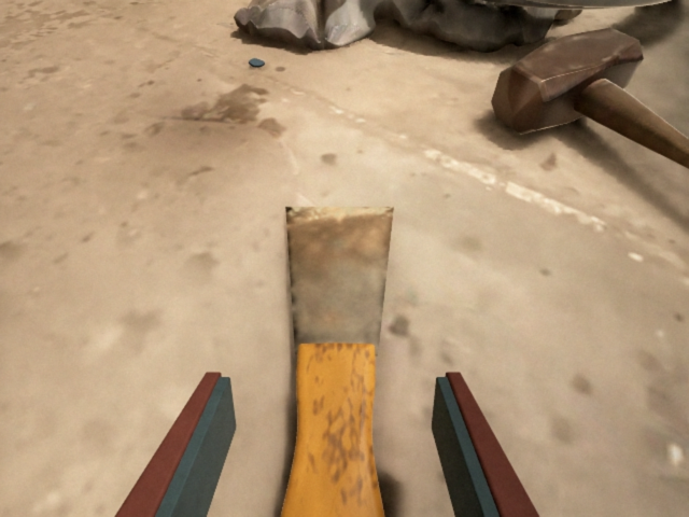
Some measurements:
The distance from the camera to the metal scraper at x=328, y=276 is 19.2 cm.
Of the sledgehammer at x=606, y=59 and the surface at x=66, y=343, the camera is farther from the sledgehammer at x=606, y=59.
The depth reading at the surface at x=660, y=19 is 36.3 cm.
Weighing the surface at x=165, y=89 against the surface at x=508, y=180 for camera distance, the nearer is the surface at x=508, y=180.
